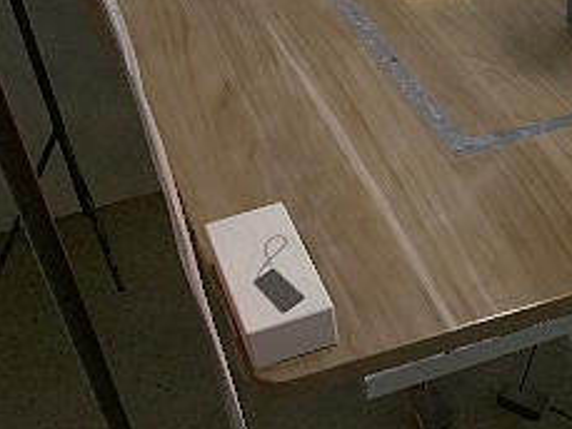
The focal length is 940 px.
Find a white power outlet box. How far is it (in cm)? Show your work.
Position in the image: (278, 318)
Edge pixels: (227, 301), (314, 268)
Apparent size = √((314 − 227)² + (301 − 268)²) = 93 px
True size ≈ 7.4 cm
Depth = focal length × true size / apparent size = 940 × 7.4 / 93 = 74.8 cm
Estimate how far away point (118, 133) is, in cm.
221.4
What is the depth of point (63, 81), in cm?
208.8
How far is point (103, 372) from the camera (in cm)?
87.1
